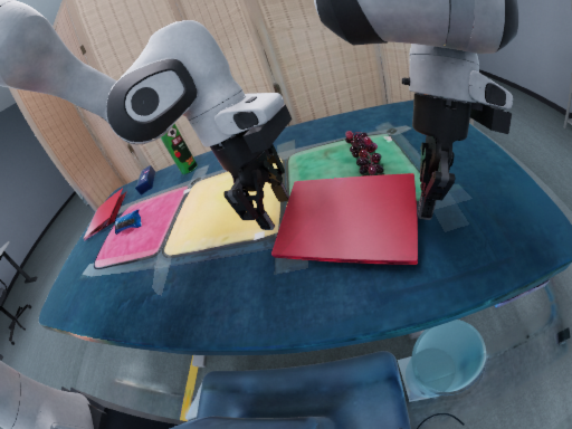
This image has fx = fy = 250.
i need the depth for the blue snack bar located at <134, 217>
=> About 0.608 meters.
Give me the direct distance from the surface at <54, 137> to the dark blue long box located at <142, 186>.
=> About 0.567 meters.
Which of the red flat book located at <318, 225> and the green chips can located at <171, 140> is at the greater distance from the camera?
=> The green chips can.
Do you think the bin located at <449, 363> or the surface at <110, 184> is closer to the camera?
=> The bin located at <449, 363>.
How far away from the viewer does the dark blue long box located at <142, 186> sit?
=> About 0.786 meters.
